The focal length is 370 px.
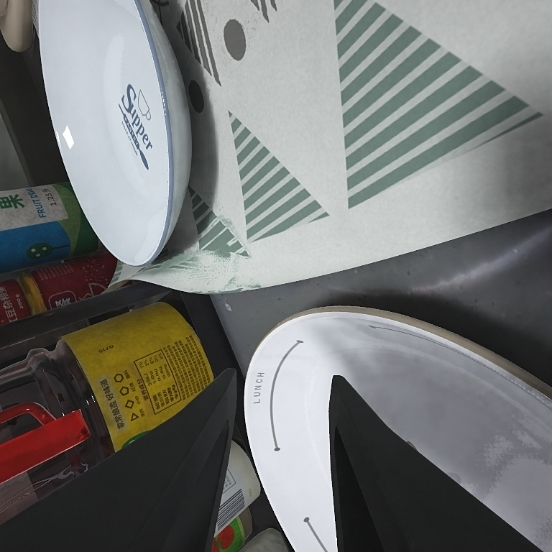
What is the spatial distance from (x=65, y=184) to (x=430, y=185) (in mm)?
363

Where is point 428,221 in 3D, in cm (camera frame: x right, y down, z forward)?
(5.5, -1.9, 13.4)

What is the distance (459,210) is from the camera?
12.5 cm

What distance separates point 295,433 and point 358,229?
5.08 inches

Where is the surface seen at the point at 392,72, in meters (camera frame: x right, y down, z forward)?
(0.040, -0.071, 0.130)

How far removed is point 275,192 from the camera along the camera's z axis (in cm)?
19.0

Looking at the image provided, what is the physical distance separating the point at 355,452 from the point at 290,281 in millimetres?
114

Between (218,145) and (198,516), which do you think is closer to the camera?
(198,516)

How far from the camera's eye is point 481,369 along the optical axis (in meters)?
0.121

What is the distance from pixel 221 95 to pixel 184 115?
22 millimetres

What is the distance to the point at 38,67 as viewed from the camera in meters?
0.418

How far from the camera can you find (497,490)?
0.142 m

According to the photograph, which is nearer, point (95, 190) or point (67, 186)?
point (95, 190)

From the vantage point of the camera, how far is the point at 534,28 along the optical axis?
0.325 ft

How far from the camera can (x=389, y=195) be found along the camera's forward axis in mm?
143

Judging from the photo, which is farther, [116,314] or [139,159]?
[116,314]

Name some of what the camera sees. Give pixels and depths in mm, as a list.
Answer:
- large white deep plate (139,199): 300 mm

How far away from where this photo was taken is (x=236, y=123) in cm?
19.7
